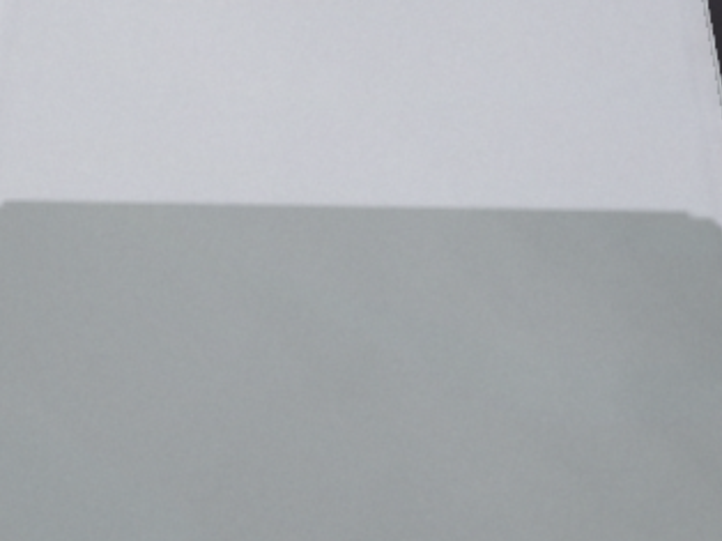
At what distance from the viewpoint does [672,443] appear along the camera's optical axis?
3.85 inches

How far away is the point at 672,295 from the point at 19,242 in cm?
4.0

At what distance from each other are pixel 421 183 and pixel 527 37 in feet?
0.049

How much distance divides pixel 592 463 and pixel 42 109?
42 mm

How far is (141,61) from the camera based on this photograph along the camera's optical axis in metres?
0.114

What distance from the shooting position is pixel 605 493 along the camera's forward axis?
96 mm

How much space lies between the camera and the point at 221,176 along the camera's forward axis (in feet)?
0.356

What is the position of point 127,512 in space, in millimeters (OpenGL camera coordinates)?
(-13, -13, -94)

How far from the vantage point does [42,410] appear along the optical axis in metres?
0.097

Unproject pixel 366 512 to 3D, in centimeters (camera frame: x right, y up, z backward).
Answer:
(0.0, -1.3, -9.4)

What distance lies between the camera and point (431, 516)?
9.4 centimetres

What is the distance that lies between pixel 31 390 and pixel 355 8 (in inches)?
1.45

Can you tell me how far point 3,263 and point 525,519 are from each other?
0.035 metres

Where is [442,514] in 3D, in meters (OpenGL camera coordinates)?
(0.004, -0.013, -0.094)

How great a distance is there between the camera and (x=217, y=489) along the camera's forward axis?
0.311ft

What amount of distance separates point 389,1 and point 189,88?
0.052 feet

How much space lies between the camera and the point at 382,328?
4.01 inches

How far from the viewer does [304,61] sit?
0.376ft
